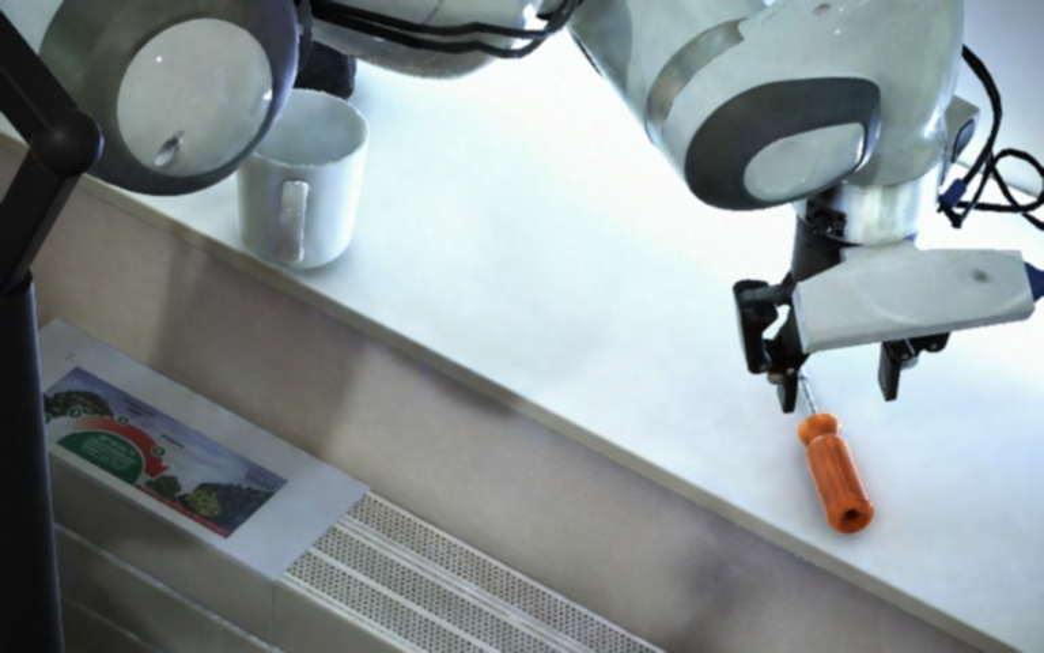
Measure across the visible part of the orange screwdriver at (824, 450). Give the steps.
Real size ≈ 2.8 cm
Endpoints: (806, 458), (846, 442)
Size in the image = √((846 − 806)² + (458 − 442)²) = 43 px
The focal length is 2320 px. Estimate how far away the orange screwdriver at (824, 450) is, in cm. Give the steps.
Depth = focal length × real size ÷ size in the image = 2320 × 2.8 ÷ 43 = 151.1 cm
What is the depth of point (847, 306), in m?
1.29
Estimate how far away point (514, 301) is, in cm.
163.8
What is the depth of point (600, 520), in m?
1.60
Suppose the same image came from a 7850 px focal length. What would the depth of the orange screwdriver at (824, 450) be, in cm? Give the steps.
Depth = focal length × real size ÷ size in the image = 7850 × 2.8 ÷ 43 = 511.2 cm
